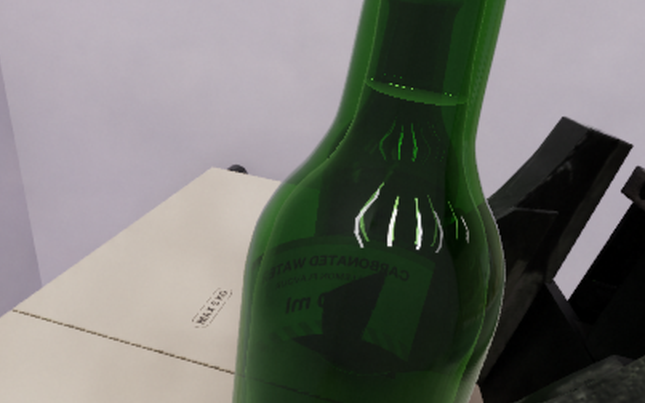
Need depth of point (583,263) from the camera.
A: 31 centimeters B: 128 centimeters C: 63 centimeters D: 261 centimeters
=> C
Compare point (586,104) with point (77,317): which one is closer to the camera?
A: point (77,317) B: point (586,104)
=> A
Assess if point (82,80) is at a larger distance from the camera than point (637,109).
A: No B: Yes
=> A
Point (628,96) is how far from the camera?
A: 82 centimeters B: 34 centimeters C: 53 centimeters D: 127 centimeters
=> C
